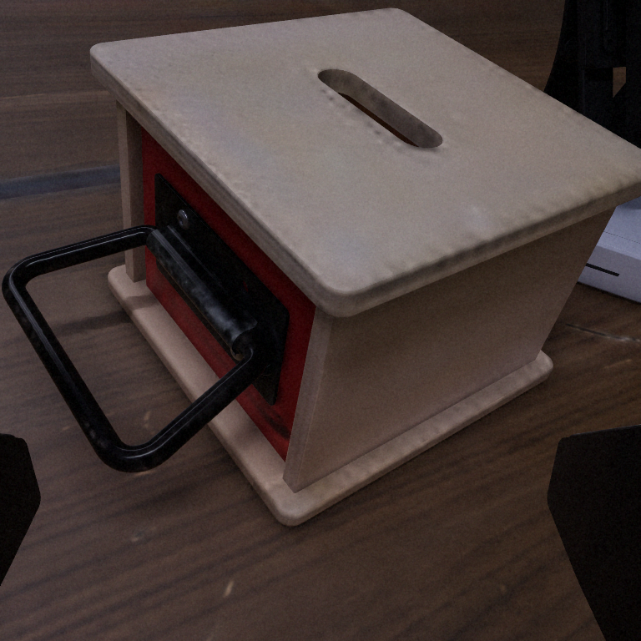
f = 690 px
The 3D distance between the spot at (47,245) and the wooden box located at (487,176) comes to 21.6 centimetres.
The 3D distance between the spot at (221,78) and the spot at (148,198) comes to 5.9 centimetres.
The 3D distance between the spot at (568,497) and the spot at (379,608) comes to 15.5 centimetres.
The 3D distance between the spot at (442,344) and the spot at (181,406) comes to 10.7 centimetres.
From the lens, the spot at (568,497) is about 9.0 centimetres away.
